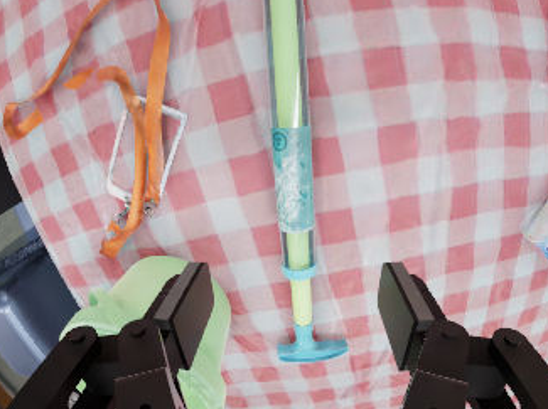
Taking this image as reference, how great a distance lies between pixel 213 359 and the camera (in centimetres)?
21.4

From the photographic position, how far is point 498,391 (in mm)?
56

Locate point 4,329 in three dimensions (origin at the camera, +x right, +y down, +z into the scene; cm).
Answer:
(-45.8, 18.7, 33.1)

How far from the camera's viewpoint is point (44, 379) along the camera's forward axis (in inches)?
2.02

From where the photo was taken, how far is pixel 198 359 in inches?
7.23

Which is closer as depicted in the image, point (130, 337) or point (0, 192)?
point (130, 337)

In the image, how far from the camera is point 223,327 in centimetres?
25.5

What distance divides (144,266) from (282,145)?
165mm

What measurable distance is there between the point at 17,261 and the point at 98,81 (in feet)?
1.393

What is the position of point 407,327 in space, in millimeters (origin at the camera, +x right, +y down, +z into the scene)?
(38, 35, 76)

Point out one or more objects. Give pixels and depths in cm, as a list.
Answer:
- orange lanyard (150, 145): 23.1 cm

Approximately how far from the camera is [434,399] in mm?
42

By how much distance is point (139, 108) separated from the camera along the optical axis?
0.722 feet

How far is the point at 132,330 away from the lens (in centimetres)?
7.0

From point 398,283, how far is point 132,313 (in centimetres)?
17.2

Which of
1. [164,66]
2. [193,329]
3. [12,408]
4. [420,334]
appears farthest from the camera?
[164,66]

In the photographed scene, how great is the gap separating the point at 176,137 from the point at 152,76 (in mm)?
54

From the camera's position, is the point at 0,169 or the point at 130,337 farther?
the point at 0,169
